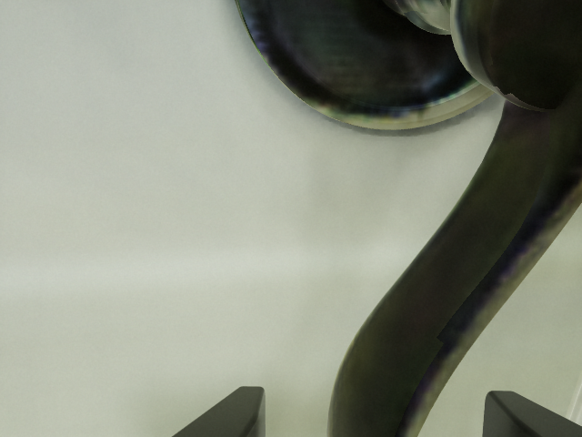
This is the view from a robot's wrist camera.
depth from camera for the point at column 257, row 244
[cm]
I'd say 13.8 centimeters.
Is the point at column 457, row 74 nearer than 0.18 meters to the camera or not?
Yep
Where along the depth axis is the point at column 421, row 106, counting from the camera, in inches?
Depth: 5.0 inches.
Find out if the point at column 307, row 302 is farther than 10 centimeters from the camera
Yep
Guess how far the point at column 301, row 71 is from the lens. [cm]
The point at column 301, row 71 sits about 11.8 centimeters away.
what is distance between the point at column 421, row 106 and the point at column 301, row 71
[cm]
The distance is about 2.5 centimeters.
